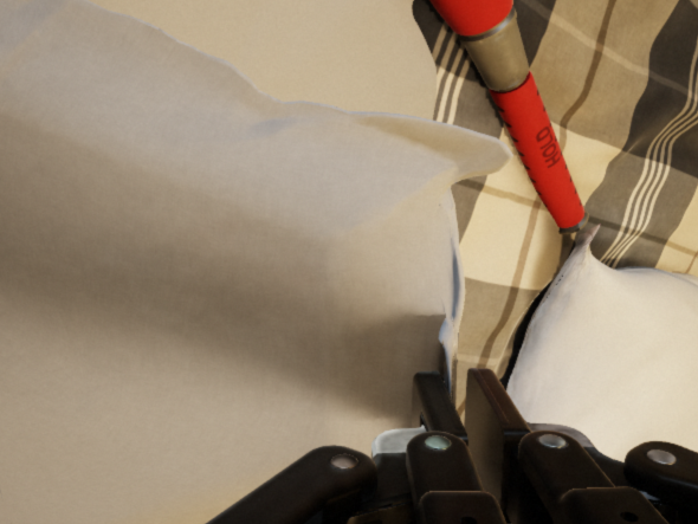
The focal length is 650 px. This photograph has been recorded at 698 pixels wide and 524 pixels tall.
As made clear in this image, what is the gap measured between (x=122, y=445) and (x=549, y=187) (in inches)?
18.53

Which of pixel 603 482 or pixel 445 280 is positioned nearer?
pixel 603 482

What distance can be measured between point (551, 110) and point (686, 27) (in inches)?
7.33

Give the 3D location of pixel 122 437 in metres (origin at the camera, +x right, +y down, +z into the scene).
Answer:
(-0.070, 0.054, 0.200)

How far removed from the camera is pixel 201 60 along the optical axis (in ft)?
0.557

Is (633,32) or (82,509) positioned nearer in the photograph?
(82,509)

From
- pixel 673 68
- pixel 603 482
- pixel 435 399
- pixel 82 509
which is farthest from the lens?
pixel 673 68

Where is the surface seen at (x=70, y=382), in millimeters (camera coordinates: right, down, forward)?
(-86, 37, 200)

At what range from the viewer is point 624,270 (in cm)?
67.6

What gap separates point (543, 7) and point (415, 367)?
1.480 ft

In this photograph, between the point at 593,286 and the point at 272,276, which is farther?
the point at 593,286

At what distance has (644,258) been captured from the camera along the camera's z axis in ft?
2.404

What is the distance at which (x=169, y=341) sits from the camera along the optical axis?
18.9 centimetres

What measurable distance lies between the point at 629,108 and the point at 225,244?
0.559 meters

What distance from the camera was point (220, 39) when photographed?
1.258ft

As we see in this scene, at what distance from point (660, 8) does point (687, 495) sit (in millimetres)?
614

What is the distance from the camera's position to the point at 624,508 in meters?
0.095

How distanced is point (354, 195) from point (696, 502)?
3.92 inches

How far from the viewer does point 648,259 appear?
73.7 centimetres

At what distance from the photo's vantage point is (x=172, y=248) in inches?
7.15

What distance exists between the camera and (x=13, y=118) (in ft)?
0.600

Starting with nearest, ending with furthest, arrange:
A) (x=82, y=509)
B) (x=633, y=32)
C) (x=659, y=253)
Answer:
1. (x=82, y=509)
2. (x=633, y=32)
3. (x=659, y=253)

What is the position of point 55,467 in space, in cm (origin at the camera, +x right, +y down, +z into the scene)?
(-9.5, 6.7, 20.9)
